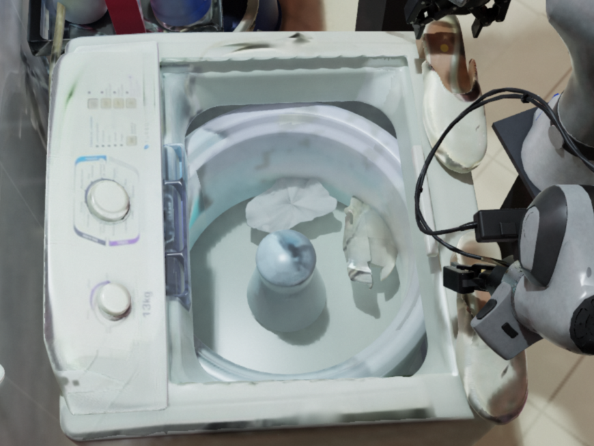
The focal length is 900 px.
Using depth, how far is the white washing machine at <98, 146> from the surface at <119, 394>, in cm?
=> Estimated: 36 cm.
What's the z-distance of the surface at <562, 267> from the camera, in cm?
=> It's about 94 cm away.
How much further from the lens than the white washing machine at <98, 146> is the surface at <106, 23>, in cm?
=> Looks like 31 cm.
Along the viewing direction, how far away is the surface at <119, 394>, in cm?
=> About 118 cm from the camera.
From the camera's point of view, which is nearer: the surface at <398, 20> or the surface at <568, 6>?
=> The surface at <568, 6> is closer to the camera.
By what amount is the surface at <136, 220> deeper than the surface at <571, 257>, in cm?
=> The surface at <136, 220> is farther by 34 cm.
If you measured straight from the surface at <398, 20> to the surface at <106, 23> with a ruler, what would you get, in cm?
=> Estimated: 64 cm.
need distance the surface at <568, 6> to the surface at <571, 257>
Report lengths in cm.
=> Just about 31 cm.
